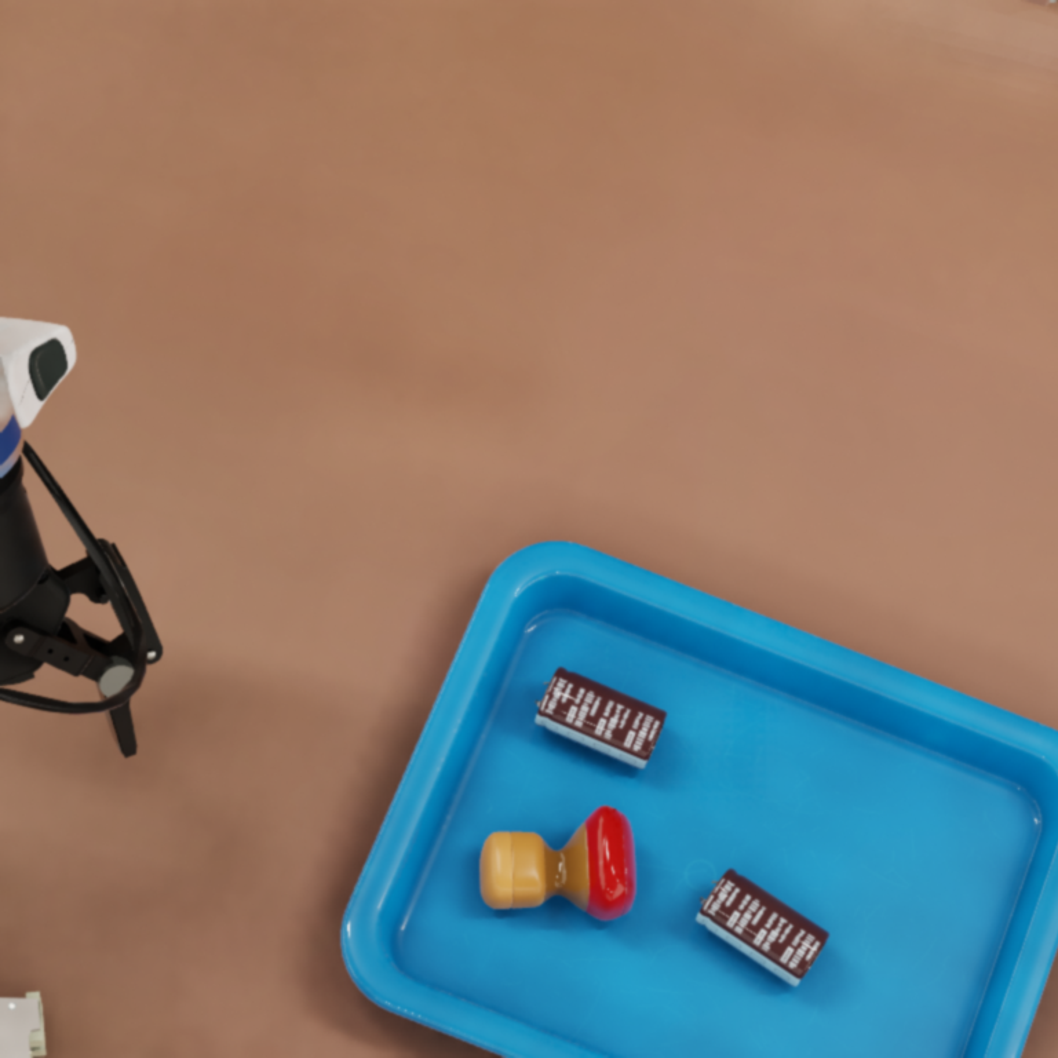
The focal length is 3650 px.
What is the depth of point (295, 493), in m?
1.910
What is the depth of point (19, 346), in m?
1.601
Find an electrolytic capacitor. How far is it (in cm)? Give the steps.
Position in the image: (638, 733)
Opposite edges: (545, 694), (656, 742)
Span in the image = √((656 − 545)² + (742 − 694)²) = 121 px
Actual span ≈ 6.1 cm
Distance from the camera = focal length × actual span / span in the image = 3650 × 6.1 / 121 = 184.0 cm
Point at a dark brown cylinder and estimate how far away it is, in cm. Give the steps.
Position in the image: (733, 901)
Opposite edges: (710, 893), (814, 961)
Span in the image = √((814 − 710)² + (961 − 893)²) = 124 px
Actual span ≈ 6.1 cm
Distance from the camera = focal length × actual span / span in the image = 3650 × 6.1 / 124 = 179.6 cm
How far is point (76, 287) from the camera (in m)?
1.941
